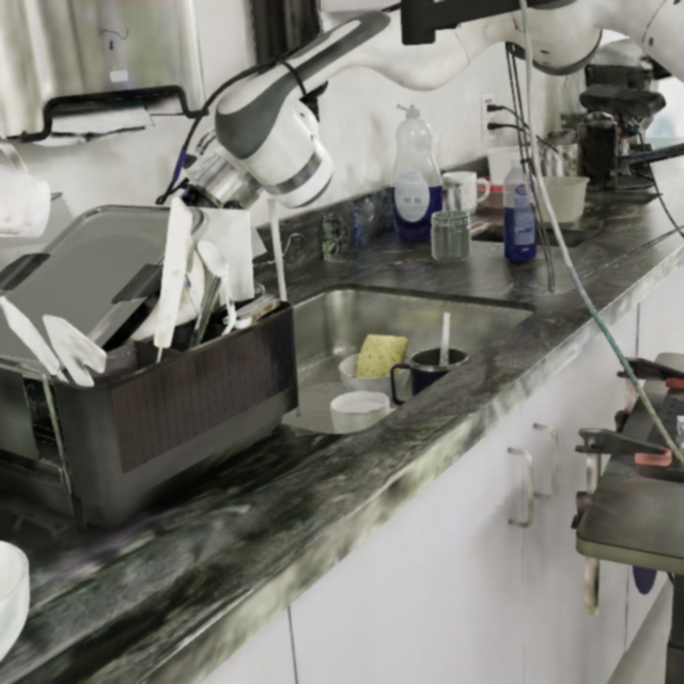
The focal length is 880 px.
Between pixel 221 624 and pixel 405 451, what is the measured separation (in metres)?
0.305

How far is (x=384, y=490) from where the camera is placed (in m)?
0.838

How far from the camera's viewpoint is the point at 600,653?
1568mm

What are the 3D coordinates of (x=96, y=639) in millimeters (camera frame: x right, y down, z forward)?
(-181, 220, 649)

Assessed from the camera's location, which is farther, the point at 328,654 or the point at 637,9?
the point at 637,9

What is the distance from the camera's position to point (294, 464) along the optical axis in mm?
896

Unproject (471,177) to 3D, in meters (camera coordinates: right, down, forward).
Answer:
(0.298, -0.377, 2.020)

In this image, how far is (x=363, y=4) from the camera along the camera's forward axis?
5.268 feet

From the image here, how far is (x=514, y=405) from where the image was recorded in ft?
3.520

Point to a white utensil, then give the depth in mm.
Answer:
[174, 278], 769 mm

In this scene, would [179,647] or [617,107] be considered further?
[617,107]

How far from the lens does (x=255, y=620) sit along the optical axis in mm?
698

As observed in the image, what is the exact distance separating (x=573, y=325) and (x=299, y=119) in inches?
18.85

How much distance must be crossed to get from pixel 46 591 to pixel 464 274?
1.008 metres

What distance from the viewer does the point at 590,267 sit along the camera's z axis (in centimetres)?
153.2

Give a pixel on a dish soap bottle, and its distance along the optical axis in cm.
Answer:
[422,184], 178.5 cm

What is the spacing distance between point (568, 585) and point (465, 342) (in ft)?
1.358

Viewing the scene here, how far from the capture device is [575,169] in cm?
226.7

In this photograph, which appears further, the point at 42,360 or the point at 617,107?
the point at 617,107
